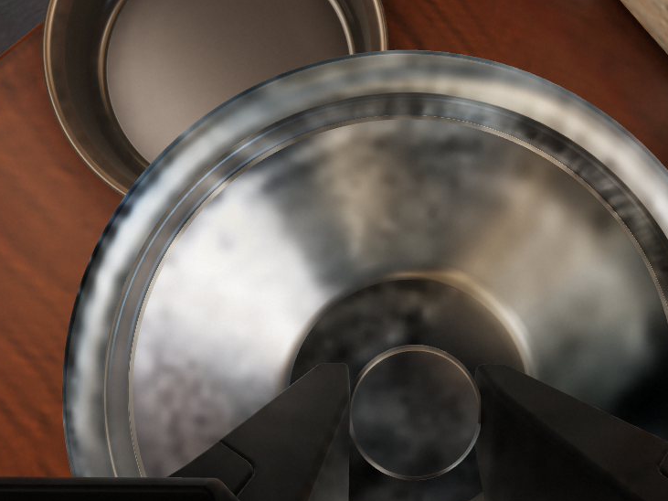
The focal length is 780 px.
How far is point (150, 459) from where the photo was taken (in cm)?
11.6

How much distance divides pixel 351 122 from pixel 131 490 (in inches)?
3.44

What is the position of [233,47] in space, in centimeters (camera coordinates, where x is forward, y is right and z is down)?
(24.5, -3.2, -6.4)

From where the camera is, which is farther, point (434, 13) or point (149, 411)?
point (434, 13)

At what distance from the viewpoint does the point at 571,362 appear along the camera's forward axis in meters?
0.113

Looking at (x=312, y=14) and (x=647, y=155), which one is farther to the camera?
(x=312, y=14)

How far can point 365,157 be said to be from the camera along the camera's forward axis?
11.5 centimetres

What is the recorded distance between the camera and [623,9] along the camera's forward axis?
0.810 feet

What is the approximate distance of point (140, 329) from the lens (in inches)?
4.57

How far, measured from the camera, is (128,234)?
0.367 ft

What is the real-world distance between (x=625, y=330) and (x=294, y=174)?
5.4cm

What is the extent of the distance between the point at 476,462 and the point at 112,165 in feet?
0.488

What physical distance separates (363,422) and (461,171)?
39 mm

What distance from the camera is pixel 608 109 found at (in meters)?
0.248

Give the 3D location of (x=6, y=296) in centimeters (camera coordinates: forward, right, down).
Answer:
(24.8, -10.4, 1.5)

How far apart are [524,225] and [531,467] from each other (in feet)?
0.137

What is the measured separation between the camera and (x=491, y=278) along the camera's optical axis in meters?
0.112

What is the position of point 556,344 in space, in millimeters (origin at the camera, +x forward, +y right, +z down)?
(113, 32, 14)

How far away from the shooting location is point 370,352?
4.39 inches

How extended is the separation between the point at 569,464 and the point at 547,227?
0.159ft
